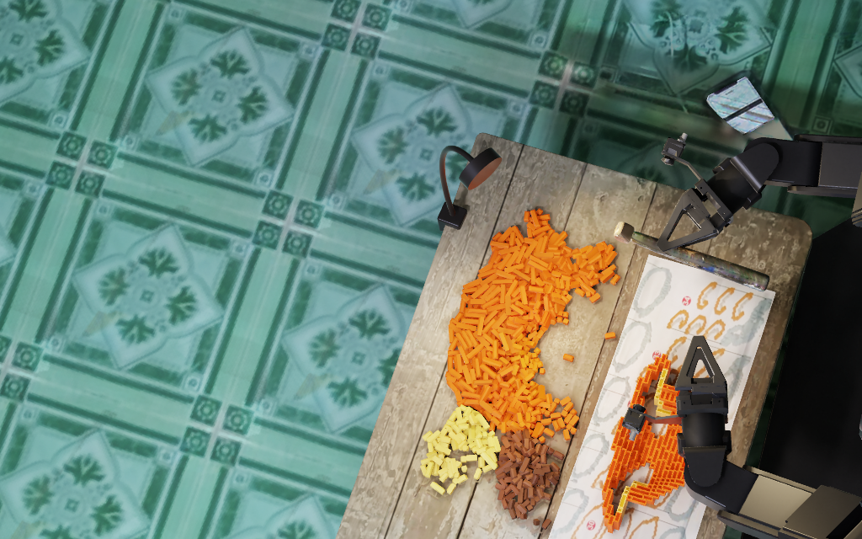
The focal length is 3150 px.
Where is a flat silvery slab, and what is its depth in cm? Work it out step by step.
Location: (748, 114)
Opposite edges: (724, 87), (753, 129)
Apparent span = √((753 - 724)² + (129 - 87)²) = 51 px
Actual span ≈ 8.2 cm
Distance from the camera = focal length · actual span / apparent span = 3150 · 8.2 / 51 = 506.5 cm
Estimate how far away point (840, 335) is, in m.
4.423
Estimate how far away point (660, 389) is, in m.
4.284
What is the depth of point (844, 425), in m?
4.376
